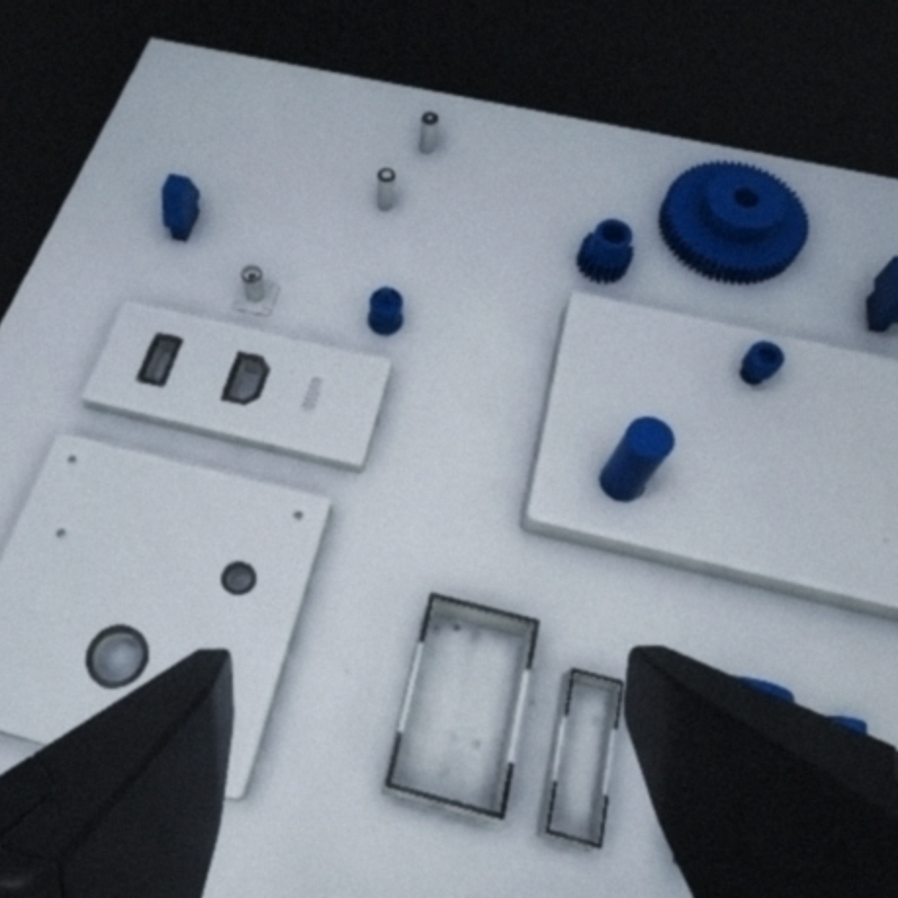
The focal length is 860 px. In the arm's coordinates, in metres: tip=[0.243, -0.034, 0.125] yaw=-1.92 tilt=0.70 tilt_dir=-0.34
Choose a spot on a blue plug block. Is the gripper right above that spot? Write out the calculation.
Blue plug block: at (885, 308)
Spot straight below the gripper: (384, 800)
Offset right in the picture ≈ 0.206 m
Offset up in the picture ≈ 0.185 m
Picture right, in the arm's axes = (cos(yaw), sin(yaw)) = (cos(-1.92), sin(-1.92)) = (-0.342, -0.940)
Picture up, in the arm's axes = (-sin(yaw), cos(yaw)) = (0.940, -0.342)
Move = offset right × picture right + offset up × picture up = 0.206 × (-0.342, -0.940) + 0.185 × (0.940, -0.342) = (0.103, -0.257) m
New position = tip + move = (0.243, -0.034) + (0.103, -0.257) = (0.346, -0.291) m
Distance to move = √(0.103² + (-0.257)²) = 0.277 m
Lined up (within 0.02 m)? 0.277 ≥ 0.02, so no
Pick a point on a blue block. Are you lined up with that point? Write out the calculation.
Blue block: at (175, 202)
Spot straight below the gripper: (384, 800)
Offset right in the picture ≈ -0.084 m
Offset up in the picture ≈ 0.237 m
Picture right, in the arm's axes = (cos(yaw), sin(yaw)) = (cos(-1.92), sin(-1.92)) = (-0.342, -0.940)
Picture up, in the arm's axes = (-sin(yaw), cos(yaw)) = (0.940, -0.342)
Move = offset right × picture right + offset up × picture up = -0.084 × (-0.342, -0.940) + 0.237 × (0.940, -0.342) = (0.252, -0.002) m
New position = tip + move = (0.243, -0.034) + (0.252, -0.002) = (0.495, -0.036) m
Distance to move = √(0.252² + (-0.002)²) = 0.252 m
Lined up (within 0.02 m)? 0.252 ≥ 0.02, so no
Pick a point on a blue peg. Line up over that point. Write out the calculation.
Blue peg: at (627, 470)
Spot straight below the gripper: (384, 800)
Offset right in the picture ≈ 0.084 m
Offset up in the picture ≈ 0.104 m
Picture right, in the arm's axes = (cos(yaw), sin(yaw)) = (cos(-1.92), sin(-1.92)) = (-0.342, -0.940)
Picture up, in the arm's axes = (-sin(yaw), cos(yaw)) = (0.940, -0.342)
Move = offset right × picture right + offset up × picture up = 0.084 × (-0.342, -0.940) + 0.104 × (0.940, -0.342) = (0.069, -0.115) m
New position = tip + move = (0.243, -0.034) + (0.069, -0.115) = (0.312, -0.149) m
Distance to move = √(0.069² + (-0.115)²) = 0.134 m
Already lined up (within 0.02 m)? 0.134 ≥ 0.02, so no
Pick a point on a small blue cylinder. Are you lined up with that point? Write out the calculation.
Small blue cylinder: at (758, 362)
Spot straight below the gripper: (384, 800)
Offset right in the picture ≈ 0.144 m
Offset up in the picture ≈ 0.152 m
Picture right, in the arm's axes = (cos(yaw), sin(yaw)) = (cos(-1.92), sin(-1.92)) = (-0.342, -0.940)
Picture up, in the arm's axes = (-sin(yaw), cos(yaw)) = (0.940, -0.342)
Move = offset right × picture right + offset up × picture up = 0.144 × (-0.342, -0.940) + 0.152 × (0.940, -0.342) = (0.094, -0.187) m
New position = tip + move = (0.243, -0.034) + (0.094, -0.187) = (0.337, -0.221) m
Distance to move = √(0.094² + (-0.187)²) = 0.209 m
Lined up (within 0.02 m)? 0.209 ≥ 0.02, so no
